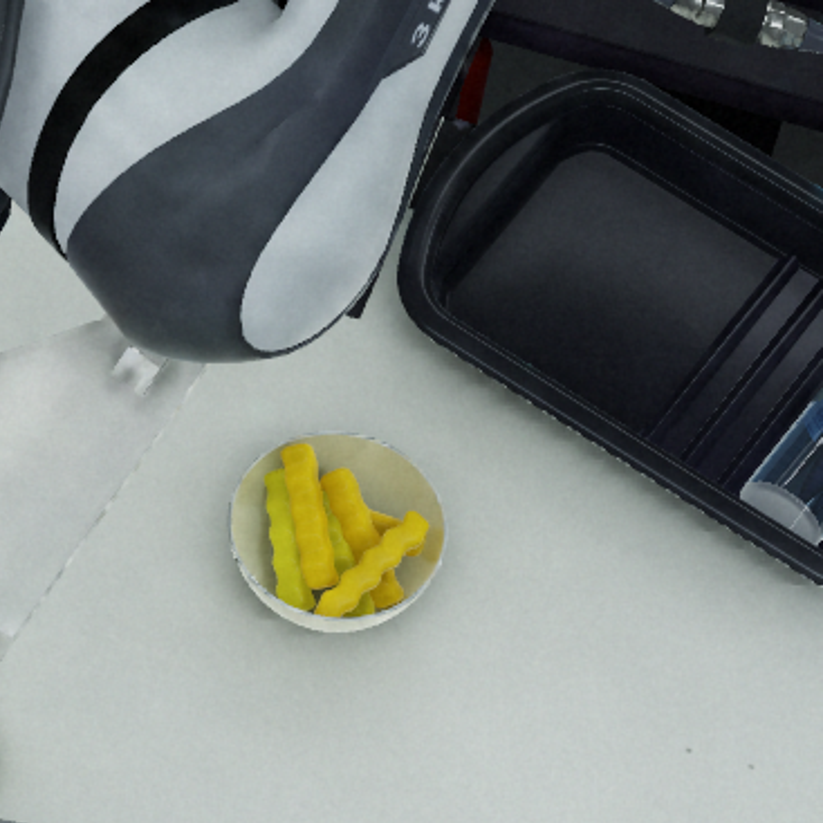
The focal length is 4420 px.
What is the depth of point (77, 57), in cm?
126.1
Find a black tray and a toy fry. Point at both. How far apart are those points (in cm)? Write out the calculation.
Black tray: at (537, 259), depth ~ 176.5 cm
Toy fry: at (317, 519), depth ~ 166.1 cm
Difference in the image plane ~ 13.9 cm
Depth difference = 176.5 - 166.1 = 10.4 cm
Straight-line distance = sqrt(difference in the image plane**2 + depth difference**2) = sqrt(13.9**2 + 10.4**2) = 17.4 cm
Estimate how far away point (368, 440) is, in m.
1.678
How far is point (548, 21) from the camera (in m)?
1.806
